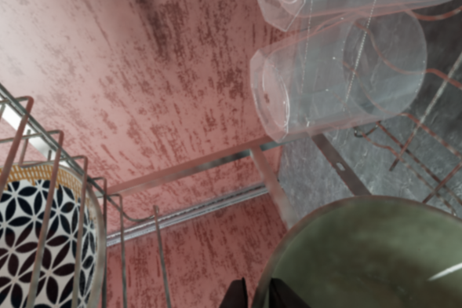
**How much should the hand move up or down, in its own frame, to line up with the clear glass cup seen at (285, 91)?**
Up 7.6cm.

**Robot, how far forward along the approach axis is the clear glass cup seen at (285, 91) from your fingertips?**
7.9cm.

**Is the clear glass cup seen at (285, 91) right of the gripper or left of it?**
Right.

